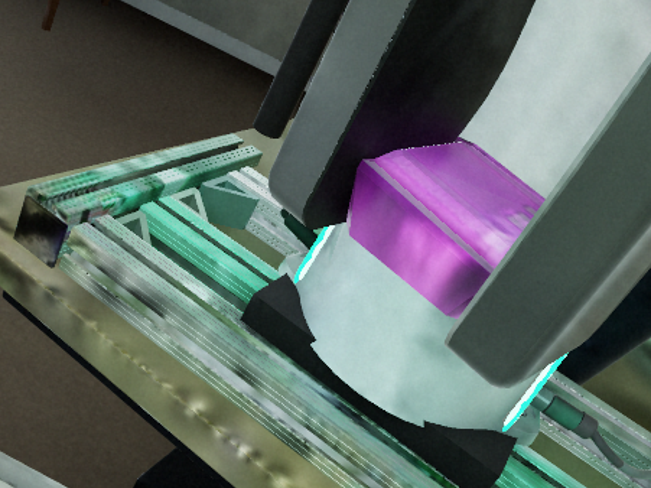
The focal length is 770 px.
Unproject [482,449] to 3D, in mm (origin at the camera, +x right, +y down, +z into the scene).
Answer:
(85, 115, 446)

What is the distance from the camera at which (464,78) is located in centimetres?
8.1

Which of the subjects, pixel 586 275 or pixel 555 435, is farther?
pixel 555 435

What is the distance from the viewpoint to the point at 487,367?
0.227ft

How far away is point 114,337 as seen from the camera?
0.463m

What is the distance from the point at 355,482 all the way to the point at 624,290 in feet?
1.273

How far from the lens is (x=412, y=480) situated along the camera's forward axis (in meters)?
0.431

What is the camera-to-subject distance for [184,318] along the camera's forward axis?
1.518 feet

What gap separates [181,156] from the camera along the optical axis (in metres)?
0.633

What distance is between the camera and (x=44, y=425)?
1.385m

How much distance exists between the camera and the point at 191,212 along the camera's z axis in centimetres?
57.3

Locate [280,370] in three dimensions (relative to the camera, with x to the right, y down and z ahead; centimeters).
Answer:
(-2.8, 7.6, 45.8)

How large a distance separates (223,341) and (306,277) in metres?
0.070

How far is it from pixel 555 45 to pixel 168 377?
0.895 feet

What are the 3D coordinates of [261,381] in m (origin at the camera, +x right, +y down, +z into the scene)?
(-0.038, 0.082, 0.452)

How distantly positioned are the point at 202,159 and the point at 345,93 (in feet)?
1.929

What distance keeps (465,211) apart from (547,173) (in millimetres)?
326

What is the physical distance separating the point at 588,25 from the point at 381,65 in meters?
0.324

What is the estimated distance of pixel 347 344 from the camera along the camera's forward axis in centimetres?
44.5
